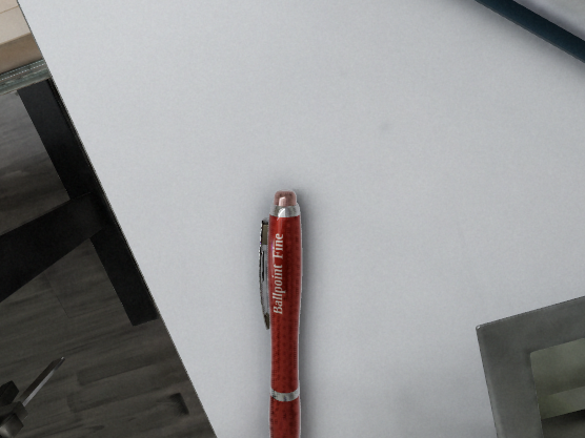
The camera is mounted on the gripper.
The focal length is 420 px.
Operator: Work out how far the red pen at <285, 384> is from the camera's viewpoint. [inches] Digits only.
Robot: 6.2
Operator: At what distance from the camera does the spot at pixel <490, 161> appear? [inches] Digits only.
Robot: 6.0
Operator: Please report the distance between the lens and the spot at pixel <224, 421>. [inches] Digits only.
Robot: 7.0
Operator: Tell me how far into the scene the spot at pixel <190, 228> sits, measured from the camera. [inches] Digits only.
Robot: 6.1
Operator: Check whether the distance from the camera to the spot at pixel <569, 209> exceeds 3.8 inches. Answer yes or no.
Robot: yes
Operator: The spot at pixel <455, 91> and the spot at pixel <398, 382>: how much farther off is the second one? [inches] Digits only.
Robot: 1.2
